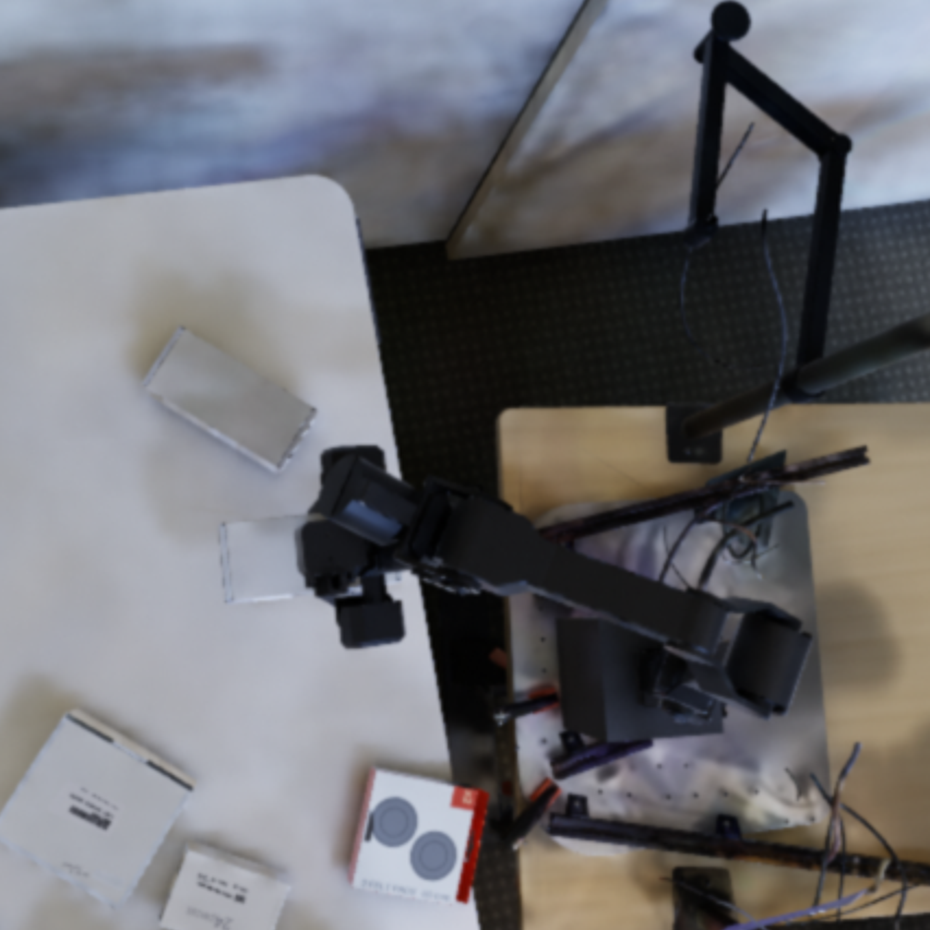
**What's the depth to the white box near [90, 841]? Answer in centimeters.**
110.3 centimeters.

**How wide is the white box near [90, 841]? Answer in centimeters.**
14.8 centimeters.

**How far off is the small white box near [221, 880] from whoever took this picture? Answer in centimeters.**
114.2 centimeters.

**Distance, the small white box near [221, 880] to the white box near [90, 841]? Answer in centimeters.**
13.7 centimeters.

